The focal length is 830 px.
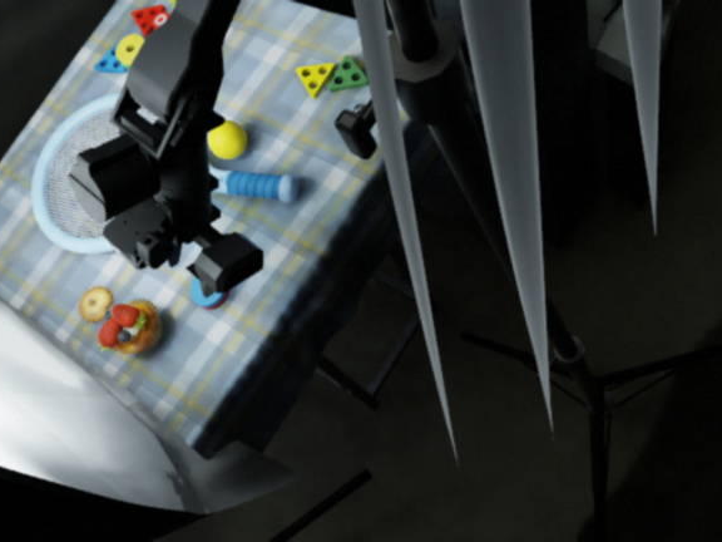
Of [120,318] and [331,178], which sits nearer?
[120,318]

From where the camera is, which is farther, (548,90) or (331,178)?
(548,90)

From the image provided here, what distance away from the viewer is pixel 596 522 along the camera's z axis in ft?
4.445

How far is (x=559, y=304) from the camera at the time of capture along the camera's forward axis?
1619 millimetres

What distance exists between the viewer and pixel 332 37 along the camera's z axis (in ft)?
3.457

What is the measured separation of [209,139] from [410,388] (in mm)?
803

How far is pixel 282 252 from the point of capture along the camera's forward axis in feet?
3.152

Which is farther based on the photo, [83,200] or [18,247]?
[18,247]

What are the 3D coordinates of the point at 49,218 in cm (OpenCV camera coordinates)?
(-40.3, -6.7, 105.9)

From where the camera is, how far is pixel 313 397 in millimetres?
1692

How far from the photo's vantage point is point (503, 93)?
11.78 inches

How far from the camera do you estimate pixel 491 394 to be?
159.2 centimetres

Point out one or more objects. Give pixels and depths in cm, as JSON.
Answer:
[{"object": "blue racket", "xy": [45, 162], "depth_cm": 109.5}, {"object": "green triangle", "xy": [355, 70], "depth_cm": 101.3}, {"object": "strawberry cupcake", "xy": [134, 336], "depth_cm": 92.4}, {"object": "small tan cookie", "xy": [95, 301], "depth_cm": 100.3}, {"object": "yellow triangle", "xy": [316, 74], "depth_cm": 102.8}, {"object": "yellow ball", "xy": [222, 139], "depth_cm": 99.0}]

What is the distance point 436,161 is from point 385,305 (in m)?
0.695

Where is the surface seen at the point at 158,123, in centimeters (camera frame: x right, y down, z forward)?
(-19.2, -14.0, 77.9)

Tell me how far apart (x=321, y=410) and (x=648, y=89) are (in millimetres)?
1318

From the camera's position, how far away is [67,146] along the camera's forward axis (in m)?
1.115

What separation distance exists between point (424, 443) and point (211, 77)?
1.036 m
